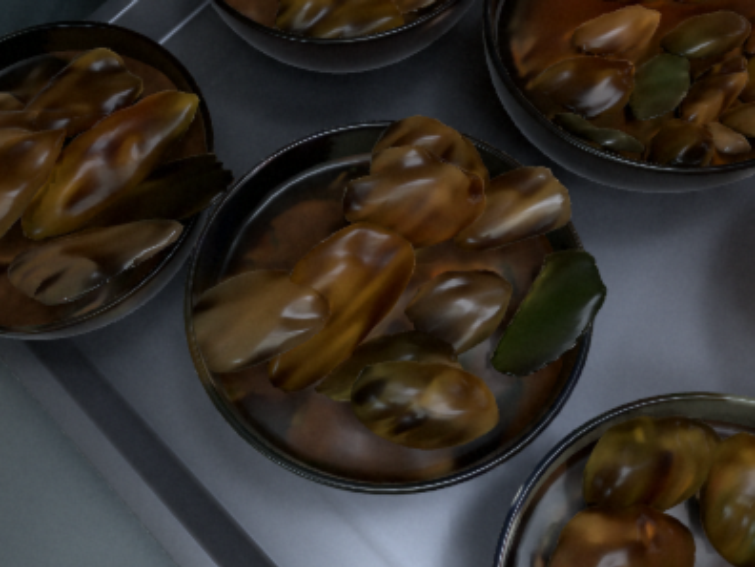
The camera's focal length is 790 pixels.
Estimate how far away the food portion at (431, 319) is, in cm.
22.4
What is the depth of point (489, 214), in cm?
21.7
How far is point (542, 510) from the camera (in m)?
0.201
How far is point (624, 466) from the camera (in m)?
0.185
